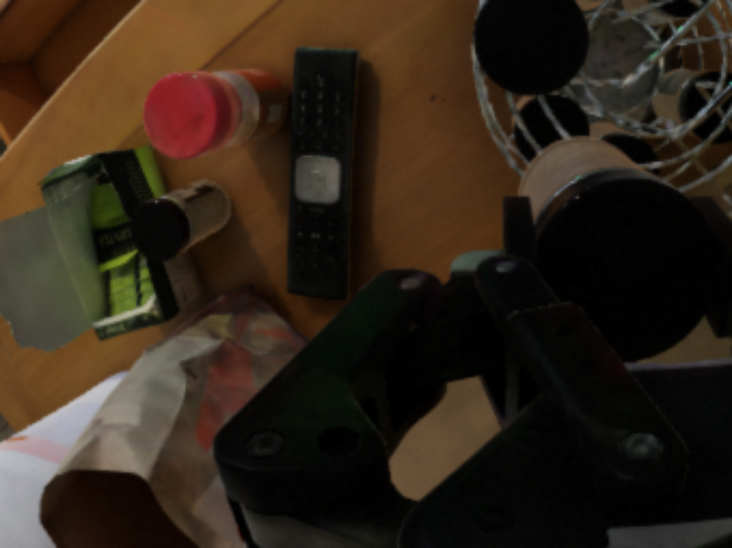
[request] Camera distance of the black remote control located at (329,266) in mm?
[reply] ~497 mm
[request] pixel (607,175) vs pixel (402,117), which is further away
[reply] Pixel (402,117)
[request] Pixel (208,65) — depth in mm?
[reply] ~494 mm
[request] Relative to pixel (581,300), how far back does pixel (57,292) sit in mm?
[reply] ~326 mm
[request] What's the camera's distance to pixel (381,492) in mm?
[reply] ~85 mm
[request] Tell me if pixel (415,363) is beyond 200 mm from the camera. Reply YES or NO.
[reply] NO
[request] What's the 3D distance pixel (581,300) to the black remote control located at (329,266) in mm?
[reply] ~364 mm
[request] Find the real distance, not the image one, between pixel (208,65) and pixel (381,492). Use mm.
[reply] ~471 mm
